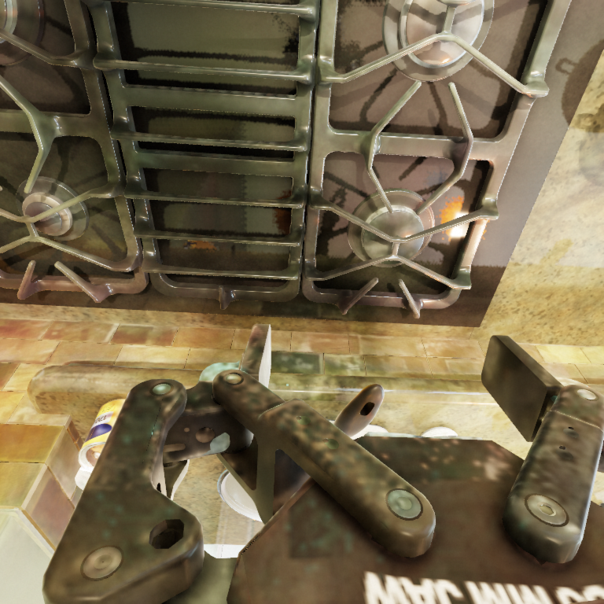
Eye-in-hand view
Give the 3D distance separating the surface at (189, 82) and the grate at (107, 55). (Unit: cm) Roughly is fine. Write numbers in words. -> Eight centimetres.
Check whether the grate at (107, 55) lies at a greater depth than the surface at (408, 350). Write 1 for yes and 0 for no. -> 0
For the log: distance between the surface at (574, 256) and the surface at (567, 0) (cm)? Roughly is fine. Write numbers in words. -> Thirty-two centimetres.
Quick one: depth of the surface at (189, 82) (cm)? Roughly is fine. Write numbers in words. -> Forty-two centimetres.
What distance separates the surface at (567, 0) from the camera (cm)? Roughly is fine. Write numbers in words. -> Thirty-five centimetres.
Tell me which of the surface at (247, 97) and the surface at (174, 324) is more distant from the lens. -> The surface at (174, 324).
